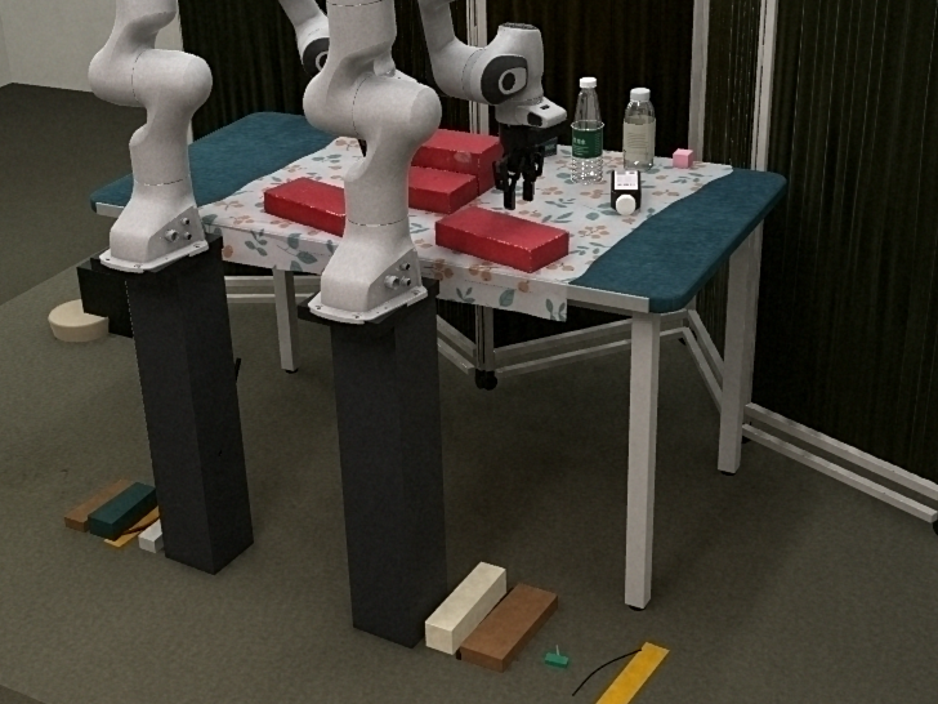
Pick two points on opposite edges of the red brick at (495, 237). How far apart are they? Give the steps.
True size ≈ 25.8 cm
Opposite edges: (436, 221), (565, 256)
Size in the image = sqrt((565 - 436)^2 + (256 - 221)^2) = 134 px
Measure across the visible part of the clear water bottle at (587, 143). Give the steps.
True size ≈ 22.3 cm
Opposite edges: (587, 77), (587, 184)
Size in the image = 184 - 77 = 107 px
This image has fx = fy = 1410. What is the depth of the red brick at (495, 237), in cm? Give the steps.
Depth = focal length * true size / size in the image = 1410 * 25.8 / 134 = 271.5 cm
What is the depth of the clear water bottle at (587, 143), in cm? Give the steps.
Depth = focal length * true size / size in the image = 1410 * 22.3 / 107 = 293.9 cm
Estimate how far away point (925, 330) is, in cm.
287.1
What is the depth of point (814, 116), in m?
2.939
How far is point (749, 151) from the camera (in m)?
3.172
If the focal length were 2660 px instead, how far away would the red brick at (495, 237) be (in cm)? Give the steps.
Depth = focal length * true size / size in the image = 2660 * 25.8 / 134 = 512.1 cm
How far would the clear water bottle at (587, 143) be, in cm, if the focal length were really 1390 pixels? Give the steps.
Depth = focal length * true size / size in the image = 1390 * 22.3 / 107 = 289.7 cm
